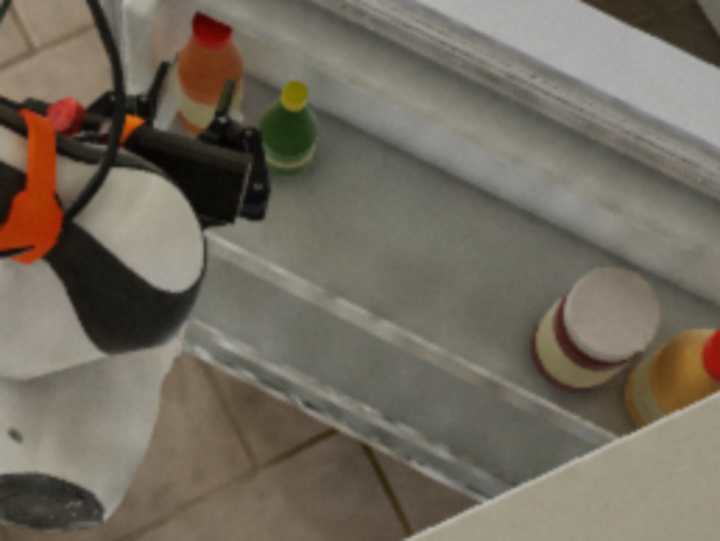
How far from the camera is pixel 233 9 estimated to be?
3.545ft

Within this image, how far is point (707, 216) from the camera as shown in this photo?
42.38 inches

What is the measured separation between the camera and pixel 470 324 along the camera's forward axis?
123.7 cm

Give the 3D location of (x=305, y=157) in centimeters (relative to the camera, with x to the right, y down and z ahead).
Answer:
(-4.1, -8.5, 122.2)

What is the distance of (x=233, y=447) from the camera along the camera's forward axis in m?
1.98

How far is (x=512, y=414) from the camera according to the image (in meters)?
1.52

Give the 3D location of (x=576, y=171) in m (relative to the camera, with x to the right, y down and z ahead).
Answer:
(0.141, -0.065, 1.075)

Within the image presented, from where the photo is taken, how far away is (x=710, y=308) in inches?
49.63

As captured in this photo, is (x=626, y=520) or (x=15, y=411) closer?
(x=626, y=520)

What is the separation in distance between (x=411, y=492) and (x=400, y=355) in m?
0.50

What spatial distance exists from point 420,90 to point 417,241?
197 mm

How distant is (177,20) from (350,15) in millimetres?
154

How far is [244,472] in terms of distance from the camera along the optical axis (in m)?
1.97

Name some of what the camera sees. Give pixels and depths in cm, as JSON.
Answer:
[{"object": "jam jar", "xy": [612, 305], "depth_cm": 112.2}, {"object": "green bottle", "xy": [291, 112], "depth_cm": 115.8}]

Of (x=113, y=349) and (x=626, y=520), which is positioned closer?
(x=626, y=520)

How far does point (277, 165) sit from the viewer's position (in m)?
1.23

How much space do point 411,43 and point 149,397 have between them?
0.32 meters
